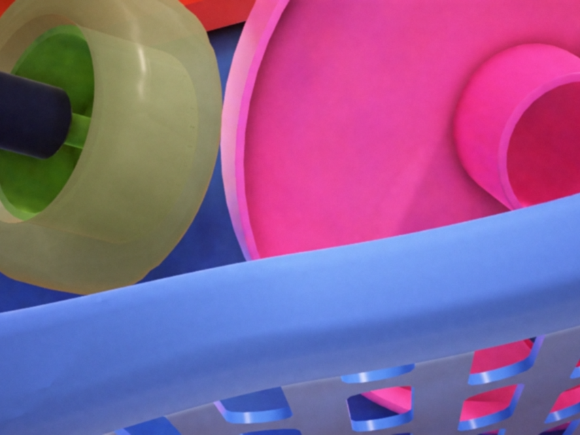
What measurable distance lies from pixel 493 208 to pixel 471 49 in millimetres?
37

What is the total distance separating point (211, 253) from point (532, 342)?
0.266 feet

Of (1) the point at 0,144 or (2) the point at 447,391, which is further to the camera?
(1) the point at 0,144

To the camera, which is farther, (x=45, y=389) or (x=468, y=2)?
(x=468, y=2)

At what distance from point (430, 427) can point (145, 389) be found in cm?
15.0

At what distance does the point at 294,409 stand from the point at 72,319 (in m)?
0.096

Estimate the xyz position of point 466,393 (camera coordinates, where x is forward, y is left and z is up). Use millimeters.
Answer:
(379, -27, -27)

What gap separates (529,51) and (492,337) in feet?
0.864

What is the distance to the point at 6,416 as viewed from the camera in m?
0.280

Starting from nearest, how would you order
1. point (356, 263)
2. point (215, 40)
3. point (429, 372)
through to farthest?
point (356, 263) < point (429, 372) < point (215, 40)

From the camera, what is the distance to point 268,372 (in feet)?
0.870

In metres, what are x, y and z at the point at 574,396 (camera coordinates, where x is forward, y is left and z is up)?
(0.553, -0.065, -0.041)

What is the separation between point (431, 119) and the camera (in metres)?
0.529

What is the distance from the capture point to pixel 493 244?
0.848 ft

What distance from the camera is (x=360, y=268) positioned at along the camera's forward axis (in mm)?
259

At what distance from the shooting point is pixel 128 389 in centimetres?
26.8

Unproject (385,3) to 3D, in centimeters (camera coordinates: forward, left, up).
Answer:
(51.8, -2.0, 4.6)

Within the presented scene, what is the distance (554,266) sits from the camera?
25.8cm

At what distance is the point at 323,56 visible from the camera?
518 mm

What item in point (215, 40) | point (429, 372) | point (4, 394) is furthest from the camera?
point (215, 40)

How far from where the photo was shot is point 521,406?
0.414 meters

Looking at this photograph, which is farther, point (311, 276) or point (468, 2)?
point (468, 2)

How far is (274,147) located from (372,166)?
0.075ft
